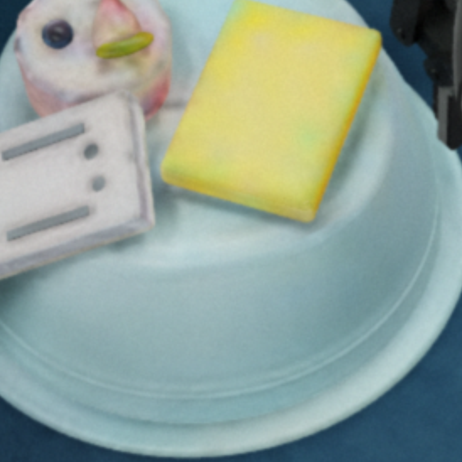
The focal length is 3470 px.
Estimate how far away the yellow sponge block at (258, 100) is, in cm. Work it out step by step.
Physical span: about 7.2 cm
Endpoints: (199, 77), (347, 136)
Span in pixels = sqrt((347 - 199)^2 + (136 - 77)^2) = 159 px
Distance from the camera = focal length * physical span / span in pixels = 3470 * 7.2 / 159 = 157.1 cm
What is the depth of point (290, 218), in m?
1.512
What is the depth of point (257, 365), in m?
1.544
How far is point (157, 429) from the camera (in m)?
1.565
